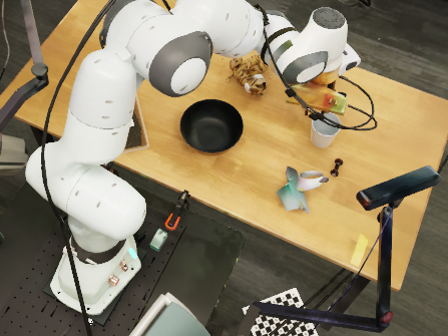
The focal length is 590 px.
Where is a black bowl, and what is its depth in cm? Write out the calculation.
Position in the image: (218, 129)
Opposite edges: (190, 147), (232, 105)
Size in pixels = sqrt((232 - 190)^2 + (147 - 105)^2) = 59 px
Actual size: about 16.3 cm
Depth = focal length * actual size / size in pixels = 590 * 16.3 / 59 = 163.0 cm
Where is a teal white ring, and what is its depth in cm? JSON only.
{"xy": [289, 200], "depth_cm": 152.4}
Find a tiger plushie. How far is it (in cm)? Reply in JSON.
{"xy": [255, 75], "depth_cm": 167.7}
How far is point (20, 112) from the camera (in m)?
1.69
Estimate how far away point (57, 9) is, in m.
2.89
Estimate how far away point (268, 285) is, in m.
2.17
